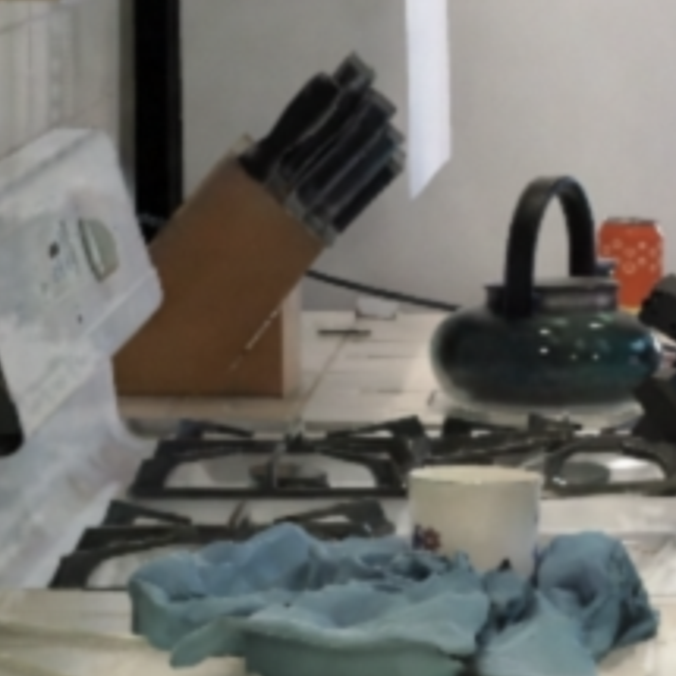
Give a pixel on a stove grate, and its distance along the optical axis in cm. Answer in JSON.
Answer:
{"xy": [488, 451], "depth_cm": 329.8}

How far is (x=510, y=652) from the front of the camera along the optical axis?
2711 mm

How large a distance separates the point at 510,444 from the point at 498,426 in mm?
158

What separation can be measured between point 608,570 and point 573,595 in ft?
0.095

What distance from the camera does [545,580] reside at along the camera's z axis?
2.824m

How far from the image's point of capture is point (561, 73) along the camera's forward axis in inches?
175.48

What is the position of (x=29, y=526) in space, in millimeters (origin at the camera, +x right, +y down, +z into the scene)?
(-232, 142, 3291)

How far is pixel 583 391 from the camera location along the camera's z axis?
3.762m

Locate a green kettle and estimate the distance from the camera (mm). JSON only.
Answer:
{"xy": [532, 372], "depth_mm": 3755}

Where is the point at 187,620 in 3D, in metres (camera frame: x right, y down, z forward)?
(-0.097, 0.181, 2.797)

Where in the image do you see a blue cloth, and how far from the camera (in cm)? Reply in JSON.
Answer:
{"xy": [441, 639], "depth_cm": 268.7}

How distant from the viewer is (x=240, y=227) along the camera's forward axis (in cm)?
386.0

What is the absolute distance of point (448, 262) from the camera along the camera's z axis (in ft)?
14.737

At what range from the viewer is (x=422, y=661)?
8.860ft

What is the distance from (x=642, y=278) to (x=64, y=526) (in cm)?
110.5

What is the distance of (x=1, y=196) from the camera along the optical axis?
3.204 meters

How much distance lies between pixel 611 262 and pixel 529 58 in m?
0.567
